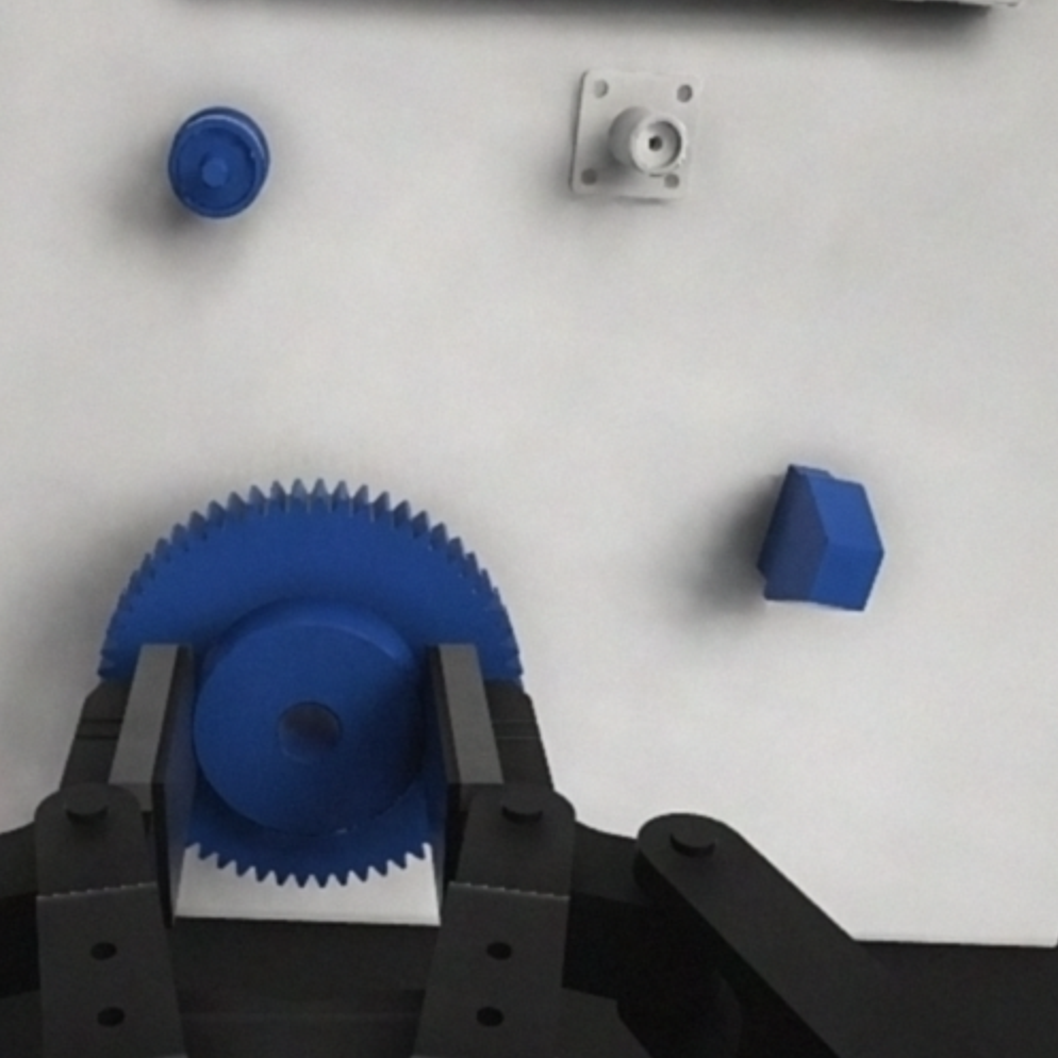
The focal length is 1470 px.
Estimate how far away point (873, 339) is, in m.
0.231
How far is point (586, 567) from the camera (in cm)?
24.5
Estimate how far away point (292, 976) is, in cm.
28.4
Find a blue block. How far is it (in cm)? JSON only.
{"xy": [824, 520], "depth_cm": 22.0}
